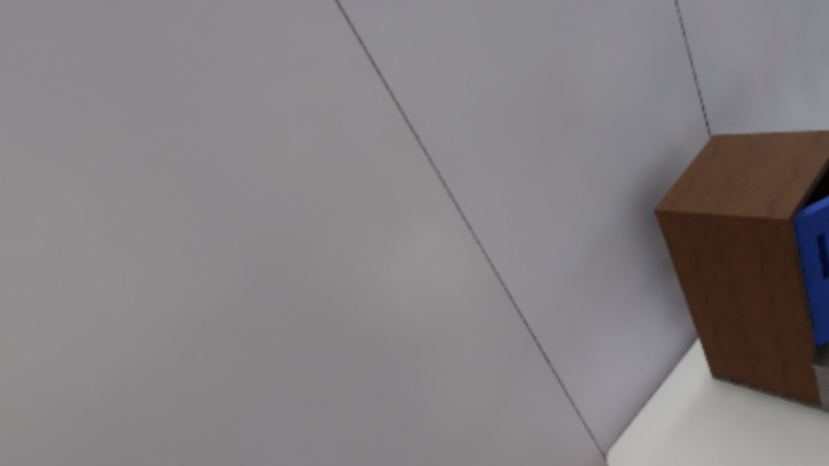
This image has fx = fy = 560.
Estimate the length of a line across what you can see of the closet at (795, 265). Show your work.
Physical span ≈ 34.8 cm
Edge pixels: (789, 132), (802, 404)
Span in pixels = √((802 − 789)² + (404 − 132)²) = 272 px
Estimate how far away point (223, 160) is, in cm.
44.0
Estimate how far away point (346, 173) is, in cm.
50.1
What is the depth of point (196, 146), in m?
0.427
